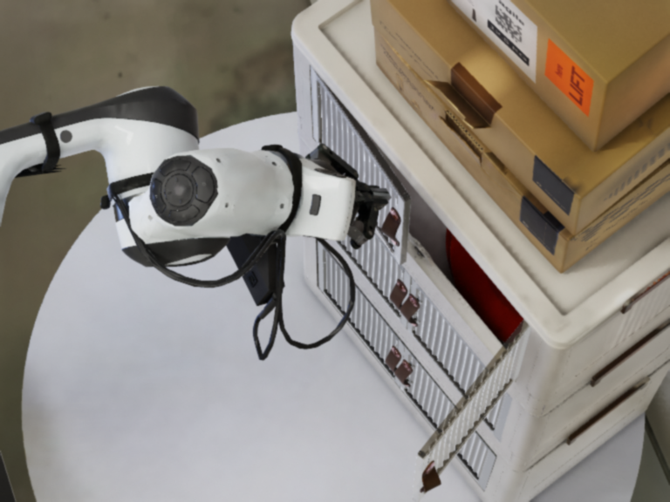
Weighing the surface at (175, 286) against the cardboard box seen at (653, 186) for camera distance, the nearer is the cardboard box seen at (653, 186).
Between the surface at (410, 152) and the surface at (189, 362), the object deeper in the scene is the surface at (189, 362).
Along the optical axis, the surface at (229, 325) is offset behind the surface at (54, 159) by 1.0 m.
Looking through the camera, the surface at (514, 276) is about 2.0 m away.
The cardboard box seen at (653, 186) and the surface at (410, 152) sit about 0.3 m from each other.
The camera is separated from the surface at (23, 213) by 3.7 m.
